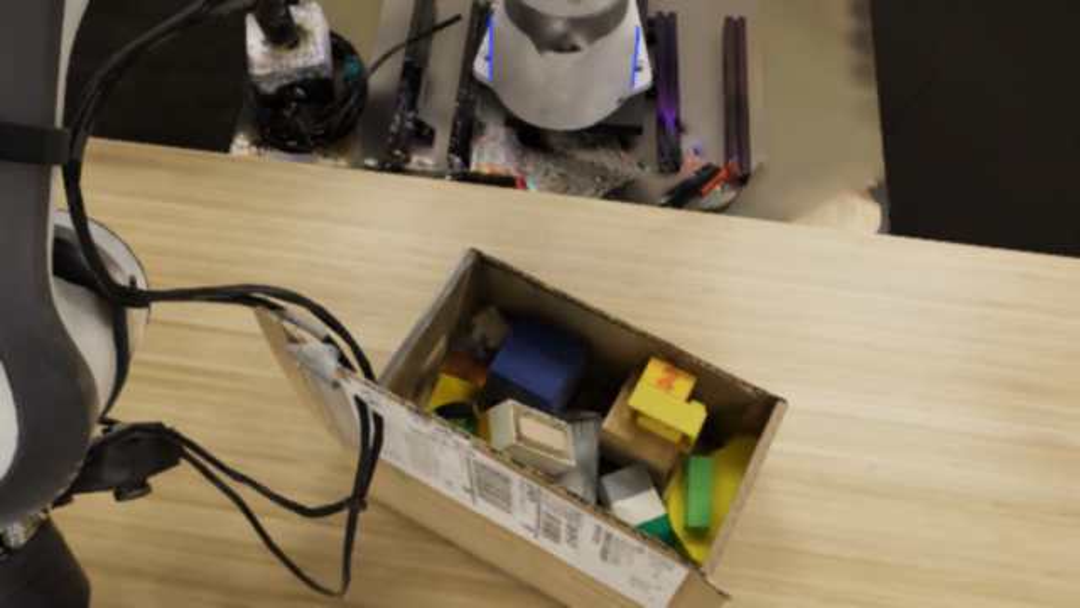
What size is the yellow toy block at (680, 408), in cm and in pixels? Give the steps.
Physical span ≈ 4.8 cm
Endpoints: (636, 386), (704, 420)
Span in pixels = √((704 − 636)² + (420 − 386)²) = 76 px
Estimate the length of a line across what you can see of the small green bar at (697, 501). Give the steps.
Physical span ≈ 4.9 cm
Endpoints: (696, 531), (700, 456)
Span in pixels = √((700 − 696)² + (531 − 456)²) = 75 px
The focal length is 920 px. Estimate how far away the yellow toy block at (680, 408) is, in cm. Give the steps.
Distance = focal length × physical span ÷ span in pixels = 920 × 4.8 ÷ 76 = 58.1 cm
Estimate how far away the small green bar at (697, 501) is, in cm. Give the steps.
Distance = focal length × physical span ÷ span in pixels = 920 × 4.9 ÷ 75 = 60.1 cm
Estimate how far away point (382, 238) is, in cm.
75.3
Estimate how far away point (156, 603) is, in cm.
61.8
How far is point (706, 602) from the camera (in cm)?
41.0
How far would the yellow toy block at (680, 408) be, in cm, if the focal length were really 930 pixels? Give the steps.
Distance = focal length × physical span ÷ span in pixels = 930 × 4.8 ÷ 76 = 58.7 cm
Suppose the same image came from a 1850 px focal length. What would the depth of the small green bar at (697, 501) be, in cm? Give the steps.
Distance = focal length × physical span ÷ span in pixels = 1850 × 4.9 ÷ 75 = 120.9 cm
